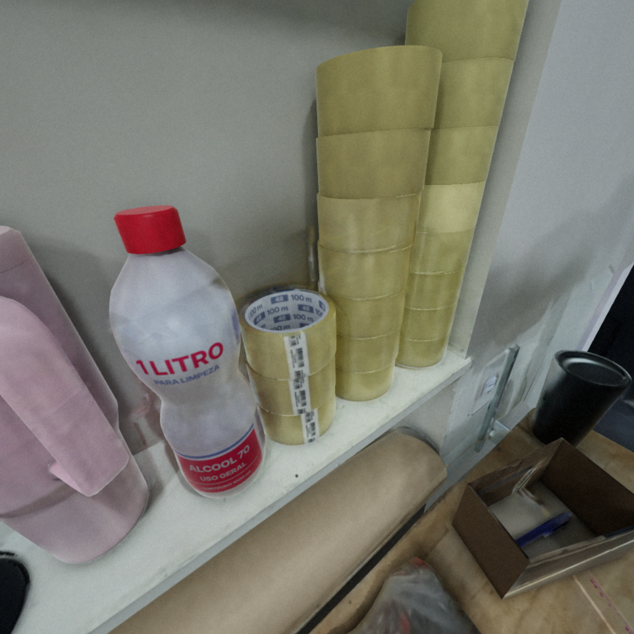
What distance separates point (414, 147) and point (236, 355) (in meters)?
0.208

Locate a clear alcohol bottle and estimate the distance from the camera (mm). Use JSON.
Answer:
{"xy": [199, 368], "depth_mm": 180}

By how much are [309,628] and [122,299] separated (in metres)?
0.637

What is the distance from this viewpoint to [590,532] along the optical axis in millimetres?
397

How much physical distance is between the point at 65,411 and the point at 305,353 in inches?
6.11

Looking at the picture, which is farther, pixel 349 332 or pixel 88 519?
pixel 349 332

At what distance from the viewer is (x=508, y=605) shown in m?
0.342

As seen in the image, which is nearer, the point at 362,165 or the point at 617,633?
the point at 362,165

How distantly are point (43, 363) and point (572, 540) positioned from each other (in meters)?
0.604

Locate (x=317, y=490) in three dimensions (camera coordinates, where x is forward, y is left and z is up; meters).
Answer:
(0.423, 0.001, -0.256)

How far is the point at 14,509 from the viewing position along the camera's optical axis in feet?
0.539

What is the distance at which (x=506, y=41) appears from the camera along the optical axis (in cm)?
22.3

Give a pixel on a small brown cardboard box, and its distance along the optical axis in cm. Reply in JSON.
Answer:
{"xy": [525, 488], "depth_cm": 45.0}

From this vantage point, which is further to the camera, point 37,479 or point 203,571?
point 203,571

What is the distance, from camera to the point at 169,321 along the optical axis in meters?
0.161

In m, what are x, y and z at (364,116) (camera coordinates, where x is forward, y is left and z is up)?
(0.203, -0.034, 0.145)

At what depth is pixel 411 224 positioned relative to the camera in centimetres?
25.4

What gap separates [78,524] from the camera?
19.7cm

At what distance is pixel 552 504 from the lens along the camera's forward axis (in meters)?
0.429
